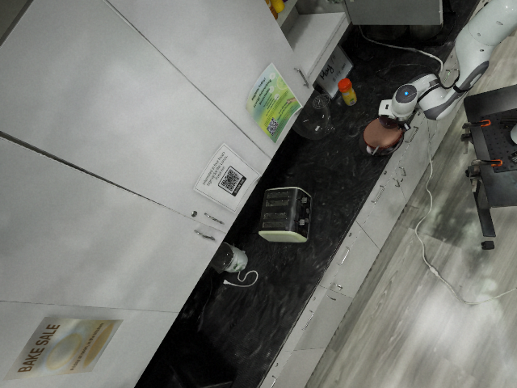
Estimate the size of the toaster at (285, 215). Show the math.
Actual size ≈ 30.5 cm
Edges: (283, 242), (288, 187)
Apparent size = √((288 − 283)² + (242 − 187)²) = 55 px
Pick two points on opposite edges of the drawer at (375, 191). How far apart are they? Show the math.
Actual size ≈ 38.8 cm
Edges: (358, 223), (392, 164)
Apparent size = √((392 − 358)² + (223 − 164)²) = 68 px
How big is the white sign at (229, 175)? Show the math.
Actual size ≈ 20.3 cm
Edges: (213, 200), (241, 158)
Apparent size = √((241 − 213)² + (200 − 158)²) = 50 px
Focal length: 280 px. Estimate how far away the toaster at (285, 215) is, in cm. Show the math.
Distance = focal length × actual size ÷ apparent size = 280 × 30.5 ÷ 55 = 155.3 cm
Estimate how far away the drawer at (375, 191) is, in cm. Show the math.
Distance = focal length × actual size ÷ apparent size = 280 × 38.8 ÷ 68 = 159.8 cm
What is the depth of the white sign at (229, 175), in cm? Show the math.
Distance = focal length × actual size ÷ apparent size = 280 × 20.3 ÷ 50 = 113.7 cm
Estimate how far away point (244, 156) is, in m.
1.182
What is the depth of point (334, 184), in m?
1.605
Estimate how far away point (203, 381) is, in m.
1.335
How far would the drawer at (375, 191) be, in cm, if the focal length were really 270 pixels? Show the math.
Distance = focal length × actual size ÷ apparent size = 270 × 38.8 ÷ 68 = 154.1 cm
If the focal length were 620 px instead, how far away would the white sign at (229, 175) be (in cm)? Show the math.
Distance = focal length × actual size ÷ apparent size = 620 × 20.3 ÷ 50 = 251.7 cm
